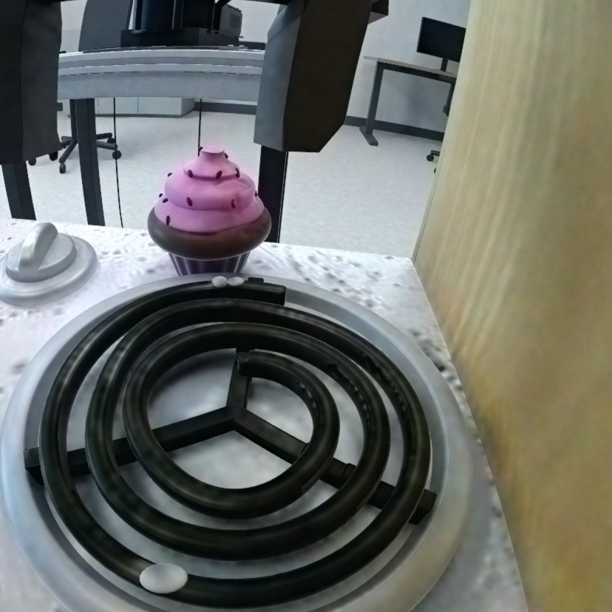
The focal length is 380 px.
[INFO] lens-to-spot at pixel (183, 264) distance: 14.6 centimeters
[INFO] sensor-to-pink cupcake near (215, 203) distance: 12.9 centimeters
[INFO] depth reading for the spot at pixel (381, 273): 18.1 centimeters
[INFO] depth at the spot at pixel (188, 32): 27.7 centimeters
[INFO] depth of the spot at pixel (251, 44): 52.5 centimeters
